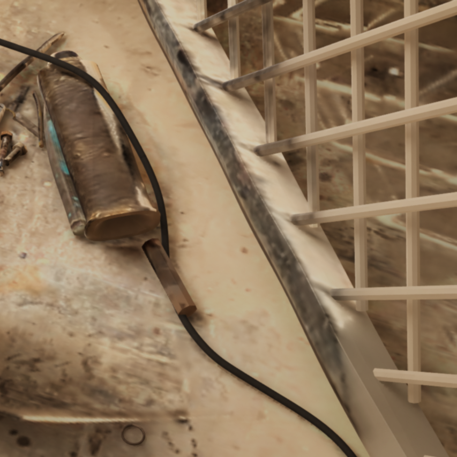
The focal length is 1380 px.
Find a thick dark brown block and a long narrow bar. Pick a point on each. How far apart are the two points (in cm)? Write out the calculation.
Thick dark brown block: at (91, 127), depth: about 152.1 cm
Long narrow bar: at (75, 210), depth: about 146.8 cm
Difference across the image: about 9.5 cm
Depth difference = 152.1 - 146.8 = 5.3 cm
Straight-line distance = sqrt(difference across the image^2 + depth difference^2) = sqrt(9.5^2 + 5.3^2) = 10.9 cm
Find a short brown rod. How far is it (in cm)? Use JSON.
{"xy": [181, 297], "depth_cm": 141.5}
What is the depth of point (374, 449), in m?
1.254
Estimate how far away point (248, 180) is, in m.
1.415
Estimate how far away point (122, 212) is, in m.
1.448
